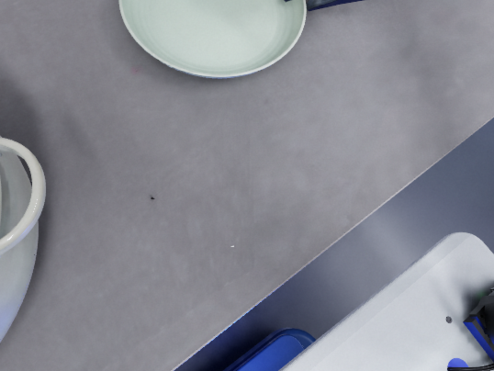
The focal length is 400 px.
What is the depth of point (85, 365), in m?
0.299
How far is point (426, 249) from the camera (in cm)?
114.6
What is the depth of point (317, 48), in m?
0.448
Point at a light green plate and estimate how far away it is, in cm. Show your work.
Location: (188, 14)
Edges: (119, 4), (305, 4)
Size in pixels = 305 − 119 = 186 px
True size ≈ 19.8 cm
Depth = focal length × true size ÷ size in pixels = 400 × 19.8 ÷ 186 = 42.6 cm
